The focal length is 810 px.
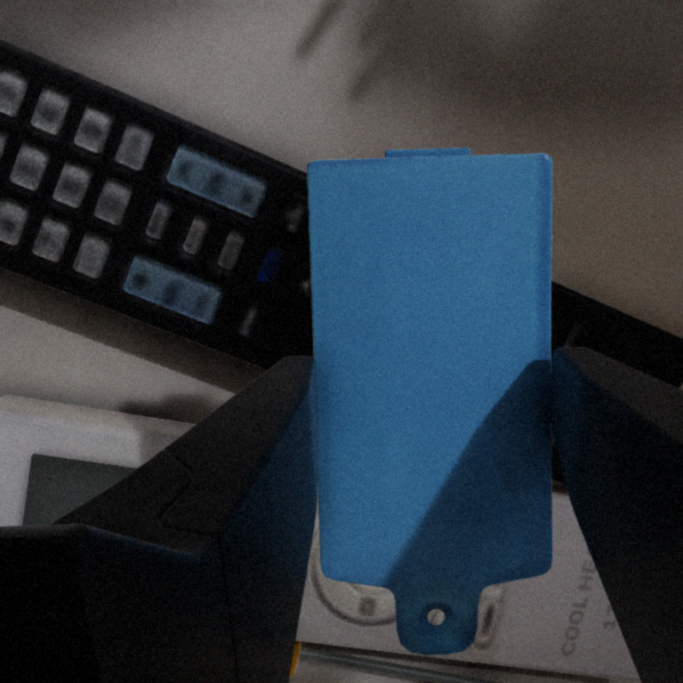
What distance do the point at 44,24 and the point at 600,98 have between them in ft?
0.476

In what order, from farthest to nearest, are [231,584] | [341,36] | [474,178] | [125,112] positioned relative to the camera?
[341,36] > [125,112] > [474,178] > [231,584]

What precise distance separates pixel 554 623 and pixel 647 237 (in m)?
0.111

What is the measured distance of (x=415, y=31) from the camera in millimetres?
210

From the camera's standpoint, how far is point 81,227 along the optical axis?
0.618ft

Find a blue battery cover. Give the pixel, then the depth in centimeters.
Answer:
(430, 249), 11.1 centimeters

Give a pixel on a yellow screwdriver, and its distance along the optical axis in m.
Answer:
(398, 669), 0.230 m

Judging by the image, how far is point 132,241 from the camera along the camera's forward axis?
0.625 ft

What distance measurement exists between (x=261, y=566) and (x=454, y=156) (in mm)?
62

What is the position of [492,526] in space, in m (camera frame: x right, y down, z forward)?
(0.021, 0.026, 0.115)

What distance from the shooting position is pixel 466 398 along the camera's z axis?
0.372 feet

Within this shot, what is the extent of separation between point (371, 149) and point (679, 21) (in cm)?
9.1

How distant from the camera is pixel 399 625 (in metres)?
0.117

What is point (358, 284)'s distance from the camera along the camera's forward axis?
0.112 m

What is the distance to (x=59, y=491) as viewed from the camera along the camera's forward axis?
19.9 centimetres

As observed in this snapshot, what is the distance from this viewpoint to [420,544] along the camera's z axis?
115mm

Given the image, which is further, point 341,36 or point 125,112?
point 341,36

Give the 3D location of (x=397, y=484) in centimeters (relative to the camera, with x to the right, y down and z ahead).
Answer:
(0.8, 2.0, 11.4)

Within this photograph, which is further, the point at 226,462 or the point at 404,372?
the point at 404,372
